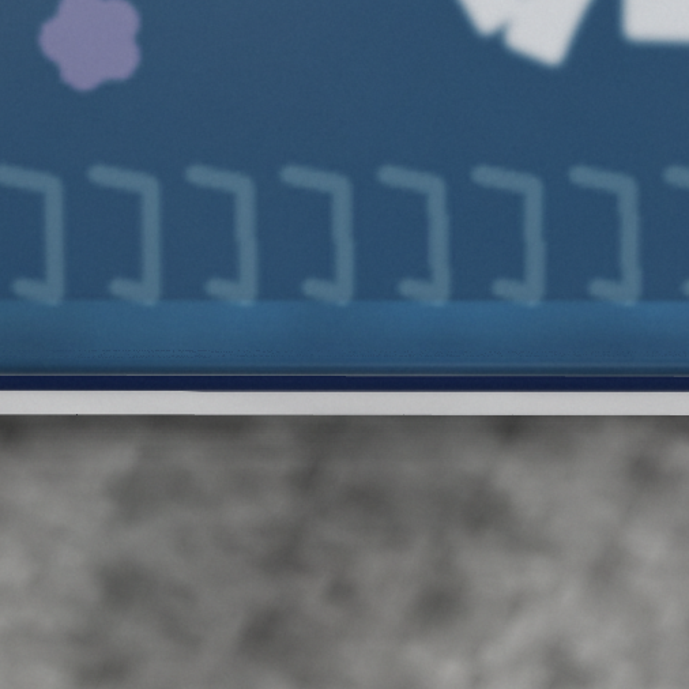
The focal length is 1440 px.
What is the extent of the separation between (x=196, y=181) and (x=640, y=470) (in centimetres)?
5.3

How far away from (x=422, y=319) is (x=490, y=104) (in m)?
0.010

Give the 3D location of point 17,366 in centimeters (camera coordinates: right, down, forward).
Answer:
(-1.5, 0.1, 6.8)

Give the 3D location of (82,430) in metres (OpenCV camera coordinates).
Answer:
(-0.020, 0.006, 0.107)

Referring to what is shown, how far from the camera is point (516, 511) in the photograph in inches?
4.26

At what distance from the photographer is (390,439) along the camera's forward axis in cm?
10.7

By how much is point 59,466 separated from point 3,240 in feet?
0.141

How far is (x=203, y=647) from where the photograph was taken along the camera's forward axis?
0.109 metres

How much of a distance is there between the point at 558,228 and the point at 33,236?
2.4 cm

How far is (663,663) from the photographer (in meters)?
0.110

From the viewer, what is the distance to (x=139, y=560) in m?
0.108

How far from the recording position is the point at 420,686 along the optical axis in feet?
0.361

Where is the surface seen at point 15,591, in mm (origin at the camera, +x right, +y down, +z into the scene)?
(-25, 19, 108)

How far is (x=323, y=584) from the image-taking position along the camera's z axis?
109 millimetres

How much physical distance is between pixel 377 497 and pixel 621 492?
0.018 metres

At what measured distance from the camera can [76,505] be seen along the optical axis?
0.108 m

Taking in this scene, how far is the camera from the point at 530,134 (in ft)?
0.220
